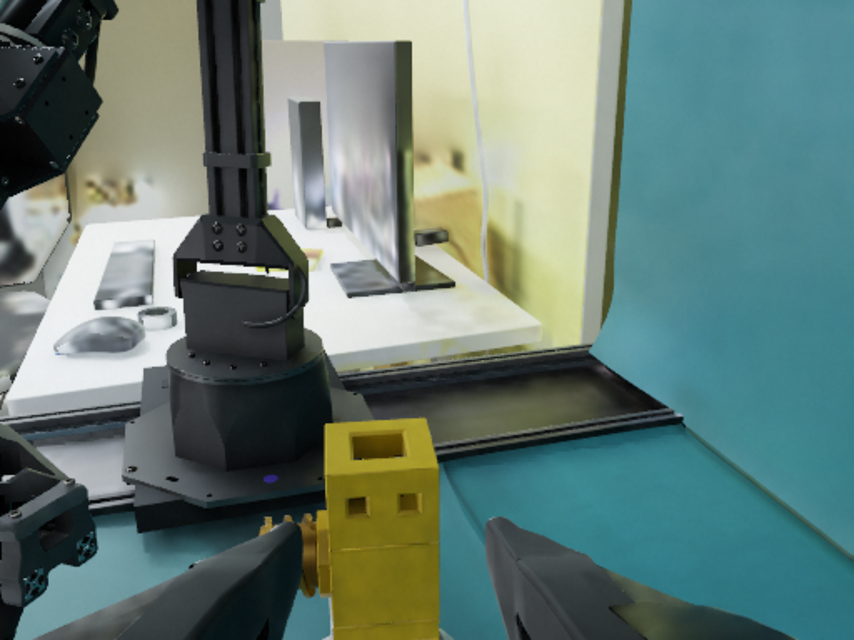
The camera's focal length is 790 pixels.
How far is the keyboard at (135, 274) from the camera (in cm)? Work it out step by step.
True span: about 8.4 cm
Edge pixels: (103, 274), (155, 274)
Span in pixels = 155 - 103 = 52 px
Distance = focal length * true span / span in pixels = 790 * 8.4 / 52 = 127.6 cm
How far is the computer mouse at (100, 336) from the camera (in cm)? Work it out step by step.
True span: about 4.7 cm
Edge pixels: (100, 316), (100, 352)
Span in pixels = 352 - 316 = 36 px
Distance = focal length * true span / span in pixels = 790 * 4.7 / 36 = 103.1 cm
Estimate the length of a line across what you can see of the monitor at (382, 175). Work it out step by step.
True span: about 37.5 cm
Edge pixels: (369, 40), (394, 293)
Span in pixels = sqrt((394 - 369)^2 + (293 - 40)^2) = 254 px
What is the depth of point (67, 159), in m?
0.363
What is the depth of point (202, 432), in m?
0.597
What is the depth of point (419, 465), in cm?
18.1
